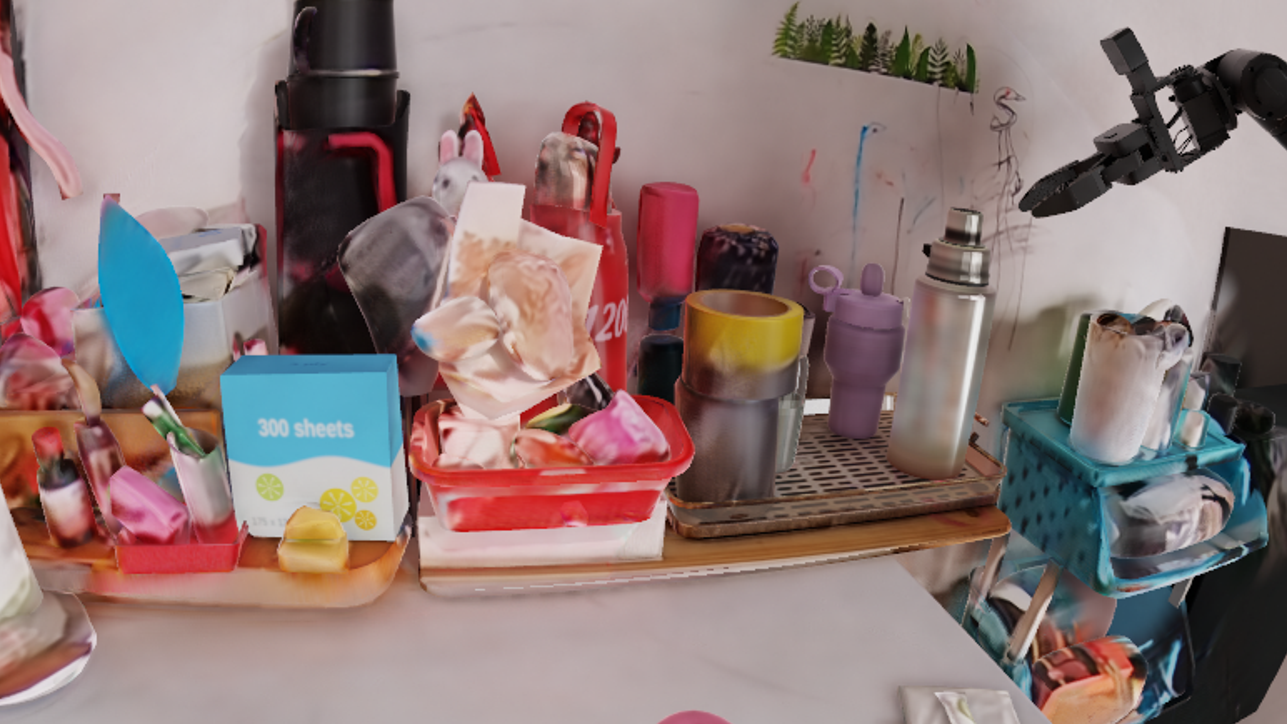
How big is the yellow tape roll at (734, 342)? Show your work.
Real span ≈ 10.0 cm
Edge pixels: (683, 342), (799, 348)
Span in pixels = √((799 − 683)² + (348 − 342)²) = 116 px
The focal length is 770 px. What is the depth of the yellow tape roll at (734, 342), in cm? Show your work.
Distance = focal length × real span / span in pixels = 770 × 10.0 / 116 = 66.4 cm
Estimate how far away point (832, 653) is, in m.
0.529
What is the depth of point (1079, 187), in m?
0.702
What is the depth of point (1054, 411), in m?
0.988
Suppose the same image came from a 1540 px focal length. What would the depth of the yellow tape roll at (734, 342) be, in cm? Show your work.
Distance = focal length × real span / span in pixels = 1540 × 10.0 / 116 = 132.8 cm
